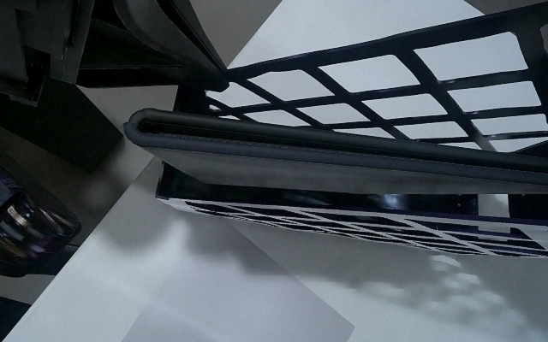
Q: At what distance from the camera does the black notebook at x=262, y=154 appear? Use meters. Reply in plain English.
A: Roughly 0.103 m.
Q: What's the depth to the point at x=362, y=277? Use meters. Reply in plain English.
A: Looks like 0.315 m.
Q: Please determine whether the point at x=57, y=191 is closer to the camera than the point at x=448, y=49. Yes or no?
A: No.
